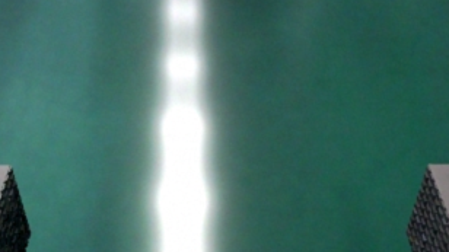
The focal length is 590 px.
Compute the lateral displacement of point column 337, row 95 from the center of the fingertips. -> right: 5.0 cm
Quick one: lateral offset from the jaws to point column 32, row 67? -> left: 7.6 cm
If the hand keeps moving straight where it points, how far until the fingertips are level with point column 337, row 95? -> 11.6 cm
